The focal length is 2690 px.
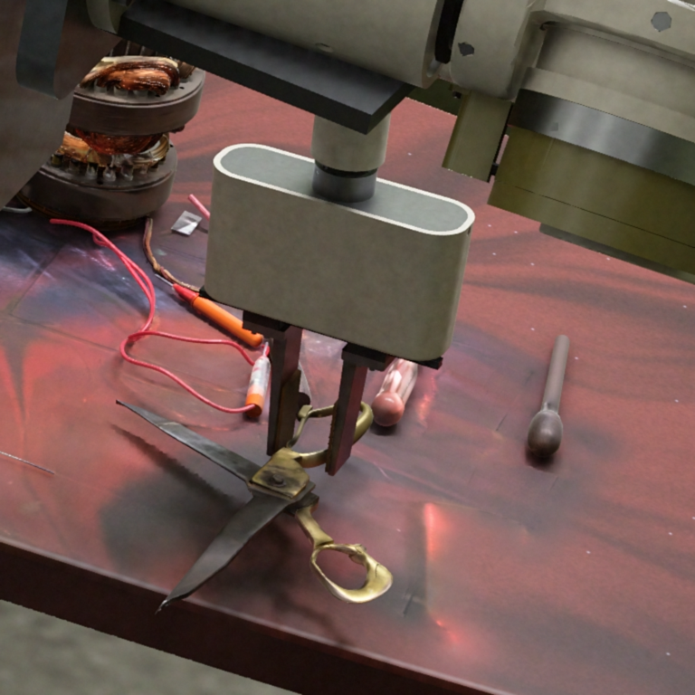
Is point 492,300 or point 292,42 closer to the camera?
point 292,42

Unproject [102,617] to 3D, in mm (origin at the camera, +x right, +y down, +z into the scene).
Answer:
(-139, 153, 1524)

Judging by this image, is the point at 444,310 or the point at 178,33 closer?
the point at 178,33

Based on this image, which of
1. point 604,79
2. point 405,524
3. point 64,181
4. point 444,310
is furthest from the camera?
point 64,181

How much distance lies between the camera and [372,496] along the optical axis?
163.0 cm

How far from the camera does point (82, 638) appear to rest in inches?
102.07

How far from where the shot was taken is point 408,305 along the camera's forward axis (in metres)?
1.50

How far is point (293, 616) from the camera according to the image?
1514 mm

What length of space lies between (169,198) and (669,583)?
47.6 cm

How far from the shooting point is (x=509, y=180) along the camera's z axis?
96.9 cm

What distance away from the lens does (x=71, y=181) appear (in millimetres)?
1783

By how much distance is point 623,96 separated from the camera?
944 mm

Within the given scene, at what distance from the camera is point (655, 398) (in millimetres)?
1797

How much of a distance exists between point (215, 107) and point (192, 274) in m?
0.24

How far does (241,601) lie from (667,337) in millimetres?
476

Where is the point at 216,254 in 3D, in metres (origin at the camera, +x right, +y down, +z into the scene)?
(-0.075, -0.053, 1.541)

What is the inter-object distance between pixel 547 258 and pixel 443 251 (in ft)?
1.47
